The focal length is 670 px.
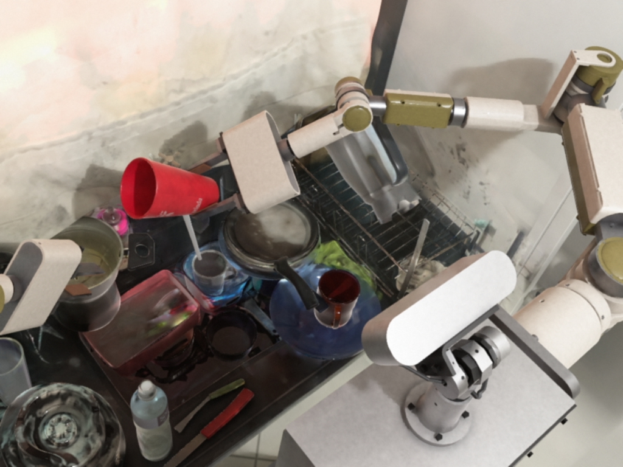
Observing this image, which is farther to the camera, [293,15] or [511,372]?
[293,15]

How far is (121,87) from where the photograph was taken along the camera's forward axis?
1.209m

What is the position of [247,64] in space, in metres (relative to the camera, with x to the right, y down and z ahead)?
(-0.133, -0.350, 1.389)

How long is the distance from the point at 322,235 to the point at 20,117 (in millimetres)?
751

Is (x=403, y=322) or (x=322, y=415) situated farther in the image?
(x=322, y=415)

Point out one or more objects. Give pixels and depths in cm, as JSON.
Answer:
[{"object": "wire dish rack", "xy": [416, 256], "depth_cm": 137.2}, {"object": "frying pan", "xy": [278, 224], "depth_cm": 150.8}, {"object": "pink plastic tub", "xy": [139, 344], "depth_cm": 139.4}, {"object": "black sink basin", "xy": [76, 339], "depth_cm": 137.6}, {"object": "red plastic cup", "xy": [148, 186], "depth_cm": 110.4}]

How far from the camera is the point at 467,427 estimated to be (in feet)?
2.213

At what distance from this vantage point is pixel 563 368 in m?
0.758

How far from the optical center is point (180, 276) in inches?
61.46

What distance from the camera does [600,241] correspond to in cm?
90.4

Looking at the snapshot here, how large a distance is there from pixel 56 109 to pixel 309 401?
1393 millimetres

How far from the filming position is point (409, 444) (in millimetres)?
663

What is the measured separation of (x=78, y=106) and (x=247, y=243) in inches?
18.34

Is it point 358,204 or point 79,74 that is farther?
point 358,204

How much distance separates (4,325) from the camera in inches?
37.37

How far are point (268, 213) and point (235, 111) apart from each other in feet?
0.789

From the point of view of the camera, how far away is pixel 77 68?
44.01 inches

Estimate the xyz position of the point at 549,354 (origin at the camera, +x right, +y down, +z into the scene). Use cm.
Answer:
(27.2, 13.8, 76.8)
